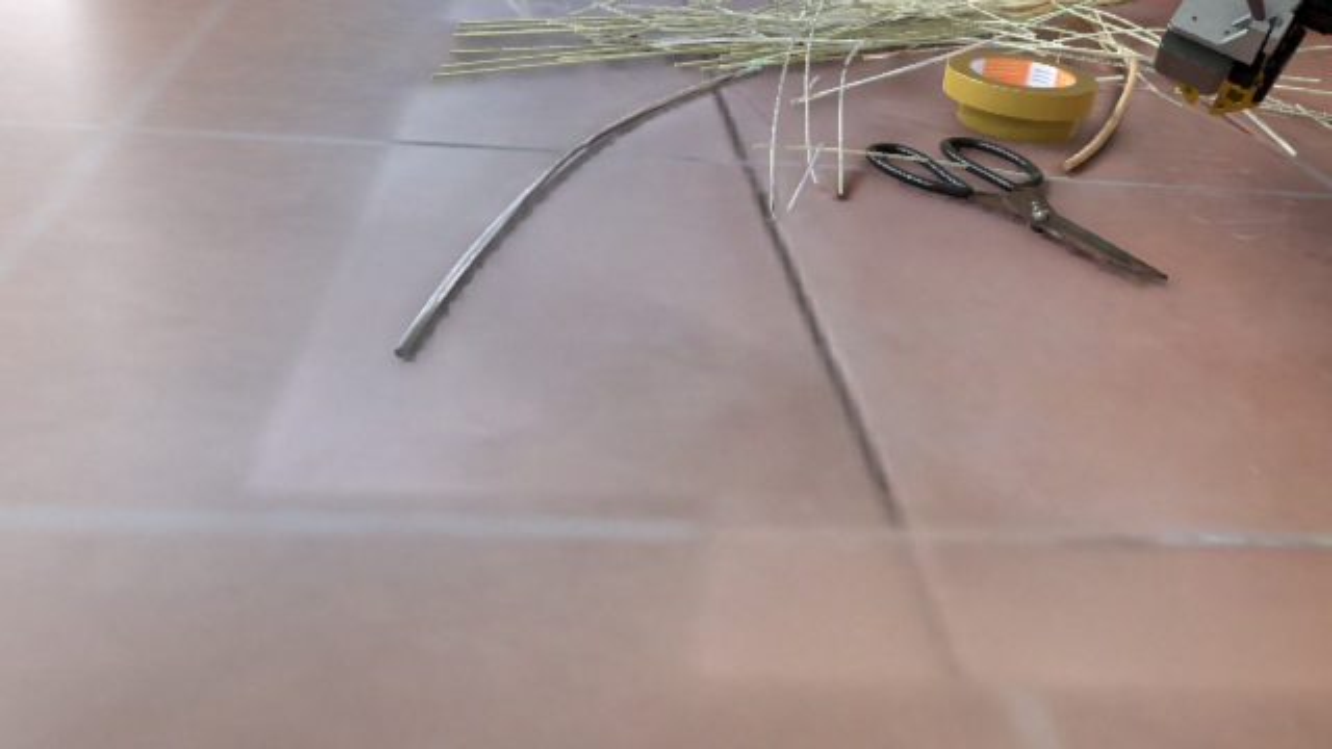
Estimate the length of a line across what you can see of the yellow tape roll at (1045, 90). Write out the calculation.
Real size ≈ 10.6 cm
Opposite edges: (945, 71), (1094, 101)
Apparent size = √((1094 - 945)² + (101 - 71)²) = 152 px
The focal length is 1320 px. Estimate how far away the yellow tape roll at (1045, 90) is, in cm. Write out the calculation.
Depth = focal length × real size / apparent size = 1320 × 10.6 / 152 = 92.1 cm
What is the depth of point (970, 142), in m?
0.897
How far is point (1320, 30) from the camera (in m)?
0.777
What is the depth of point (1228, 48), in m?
0.748
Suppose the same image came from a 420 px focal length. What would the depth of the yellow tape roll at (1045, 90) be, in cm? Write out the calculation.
Depth = focal length × real size / apparent size = 420 × 10.6 / 152 = 29.3 cm
